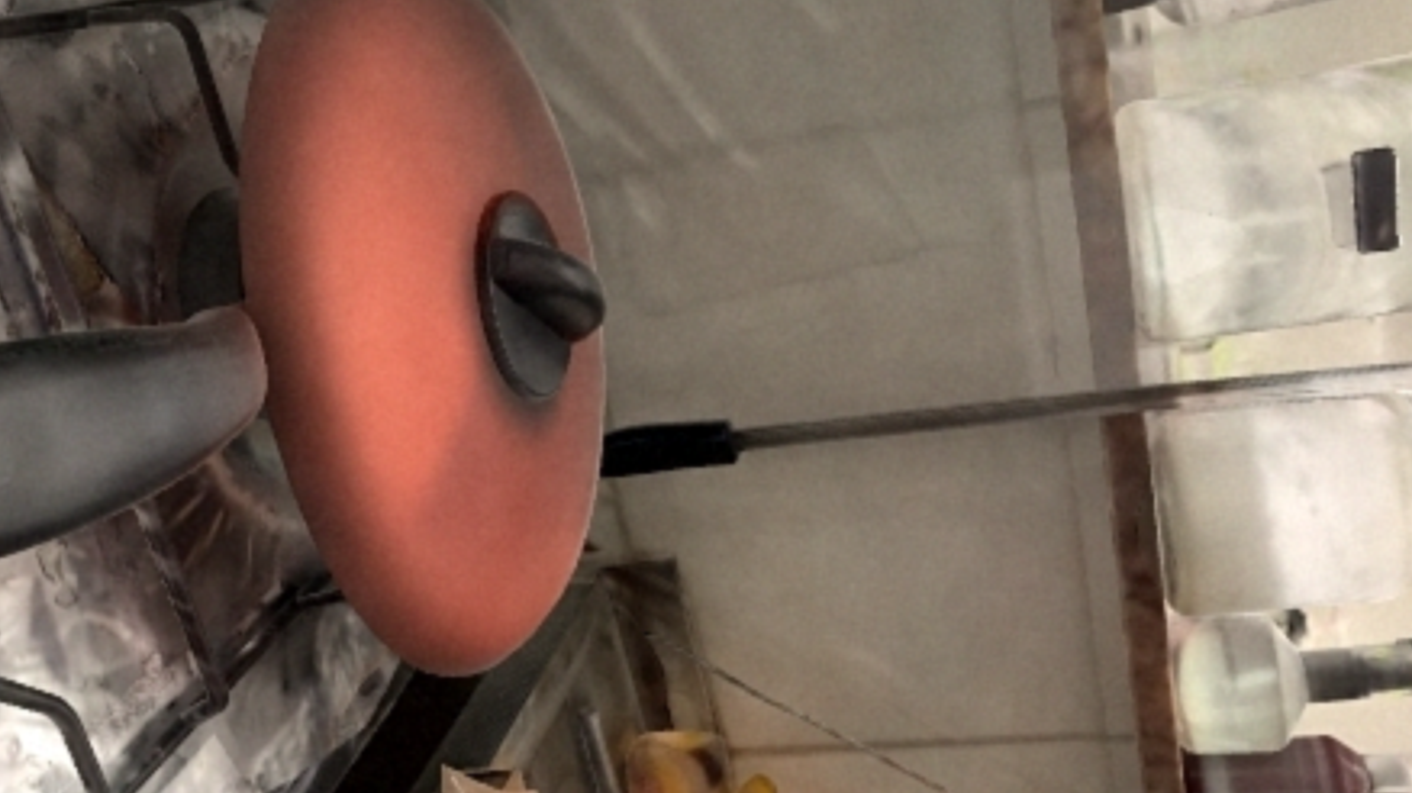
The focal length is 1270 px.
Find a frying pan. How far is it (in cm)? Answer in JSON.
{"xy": [27, 481], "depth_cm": 16.7}
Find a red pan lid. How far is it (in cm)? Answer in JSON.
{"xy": [372, 130], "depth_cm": 32.8}
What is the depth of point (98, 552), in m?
0.34
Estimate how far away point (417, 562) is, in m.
0.34
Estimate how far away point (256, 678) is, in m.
0.39
